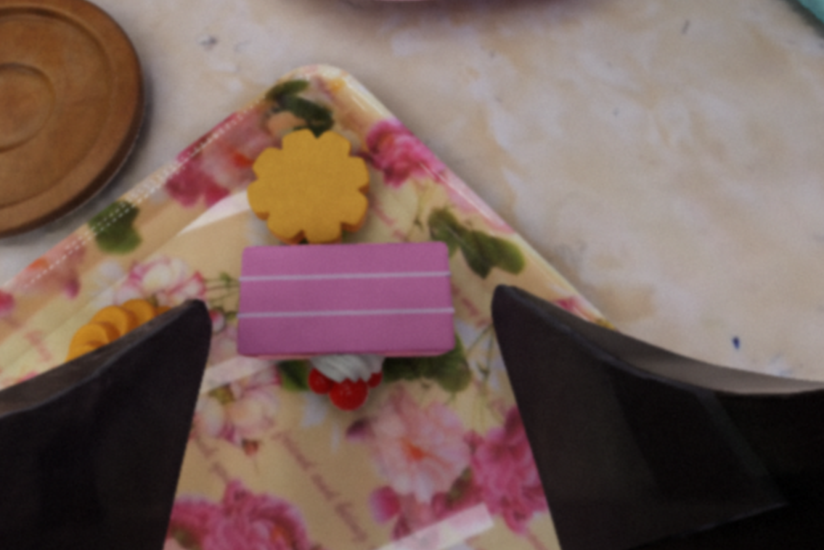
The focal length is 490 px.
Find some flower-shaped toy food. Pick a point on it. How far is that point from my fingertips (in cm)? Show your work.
Where the fingertips would meet: pixel (348, 287), depth ~ 14.1 cm
Flower-shaped toy food: pixel (315, 185), depth ~ 17.8 cm
Forward = object depth - fingertip depth = 17.8 - 14.1 = 3.7 cm
Right of the fingertips ~ -1.3 cm
Down from the fingertips ~ -3.2 cm
Straight-line distance = sqrt(forward**2 + right**2 + down**2) = sqrt(3.7**2 + (-1.3)**2 + (-3.2)**2) = 5.1 cm
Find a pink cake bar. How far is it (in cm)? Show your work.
Position in the image: (350, 291)
Edges: (238, 330), (454, 324)
Size in pixels = sqrt((454 - 238)**2 + (330 - 324)**2) = 216 px
True size ~ 6.3 cm
Depth = focal length * true size / size in pixels = 490 * 6.3 / 216 = 14.3 cm
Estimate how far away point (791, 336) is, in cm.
17.4
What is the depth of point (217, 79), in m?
0.207
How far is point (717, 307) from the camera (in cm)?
17.7
